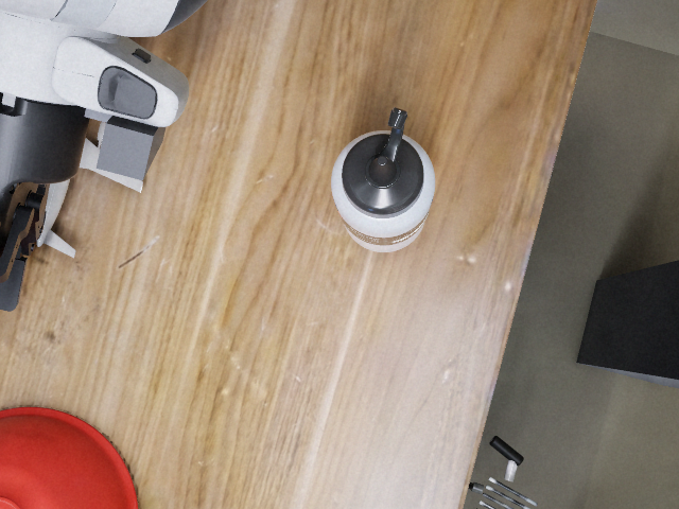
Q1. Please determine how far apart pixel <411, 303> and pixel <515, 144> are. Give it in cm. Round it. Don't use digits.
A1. Fourteen centimetres.

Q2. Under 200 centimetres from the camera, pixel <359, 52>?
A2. Yes.

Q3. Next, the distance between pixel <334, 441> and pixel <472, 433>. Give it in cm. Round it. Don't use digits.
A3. Ten centimetres.

